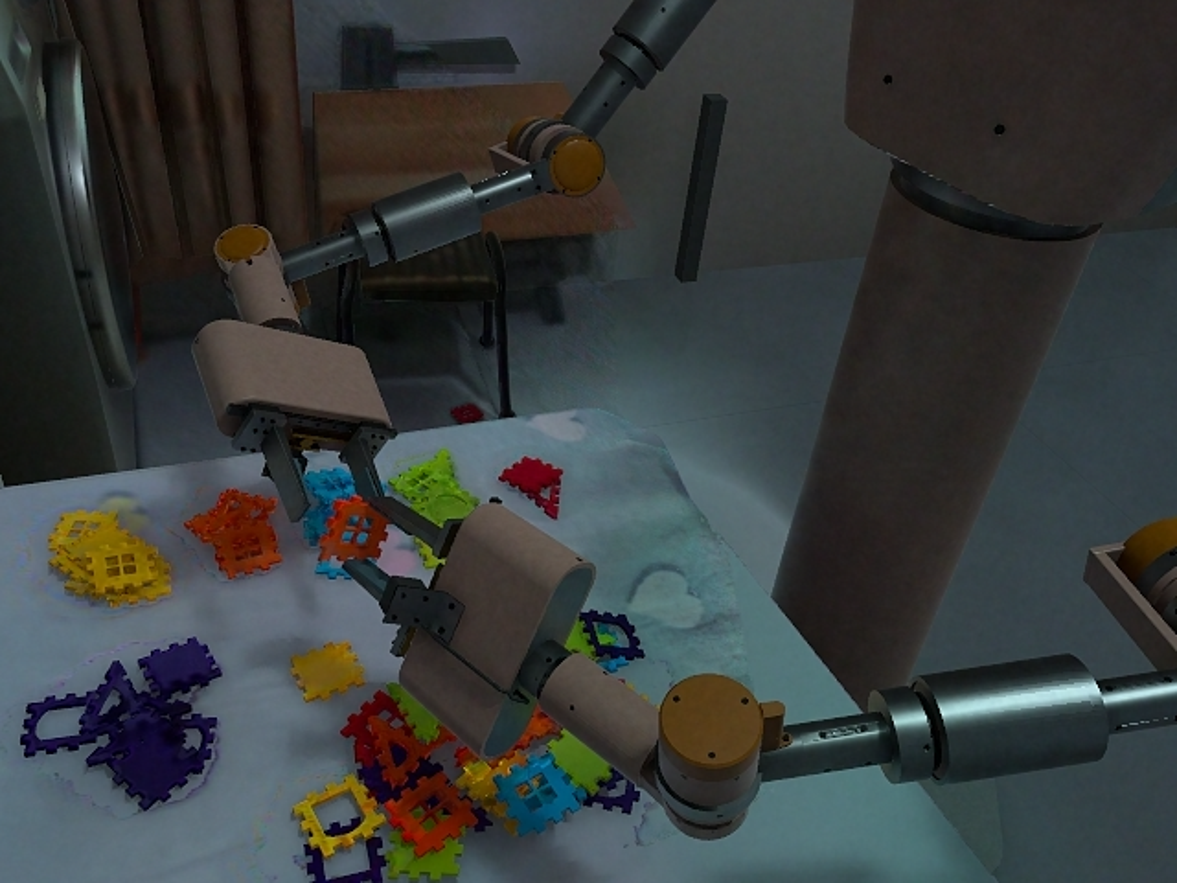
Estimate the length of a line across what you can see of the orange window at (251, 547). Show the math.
Real span ~ 5.1 cm
Opposite edges: (217, 556), (277, 541)
Span in the image = sqrt((277 - 217)**2 + (556 - 541)**2) = 62 px
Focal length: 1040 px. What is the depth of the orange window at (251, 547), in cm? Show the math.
Depth = focal length * real span / span in the image = 1040 * 5.1 / 62 = 85.5 cm
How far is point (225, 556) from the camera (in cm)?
89.8
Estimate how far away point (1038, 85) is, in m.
0.710
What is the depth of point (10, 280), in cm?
122.3
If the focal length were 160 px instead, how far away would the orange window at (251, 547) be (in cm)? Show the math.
Depth = focal length * real span / span in the image = 160 * 5.1 / 62 = 13.2 cm
